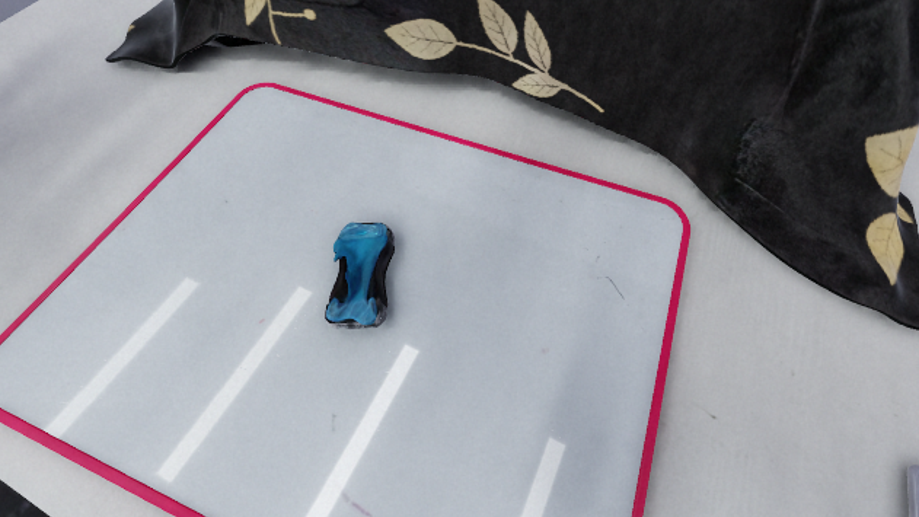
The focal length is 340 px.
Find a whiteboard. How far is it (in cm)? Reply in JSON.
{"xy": [405, 431], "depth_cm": 20.1}
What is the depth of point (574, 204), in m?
0.266
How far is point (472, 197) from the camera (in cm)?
26.9
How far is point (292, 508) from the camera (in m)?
0.185
